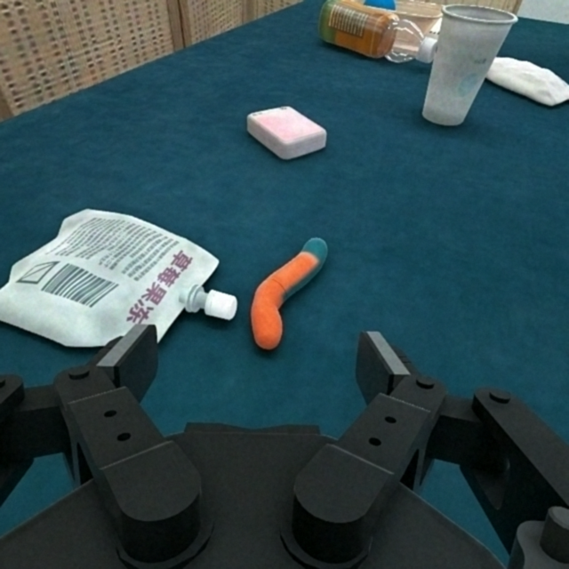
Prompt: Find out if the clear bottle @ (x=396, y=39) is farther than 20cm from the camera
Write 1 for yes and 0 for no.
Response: 1

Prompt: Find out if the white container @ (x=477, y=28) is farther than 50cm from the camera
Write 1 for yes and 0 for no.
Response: 0

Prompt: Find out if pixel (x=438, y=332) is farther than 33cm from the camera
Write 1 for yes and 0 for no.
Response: 0

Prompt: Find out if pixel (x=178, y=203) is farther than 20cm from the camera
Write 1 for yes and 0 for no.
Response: 1

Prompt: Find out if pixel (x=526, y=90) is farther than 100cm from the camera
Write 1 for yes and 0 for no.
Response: 0

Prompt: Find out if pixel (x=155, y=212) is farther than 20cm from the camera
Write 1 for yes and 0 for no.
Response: 1

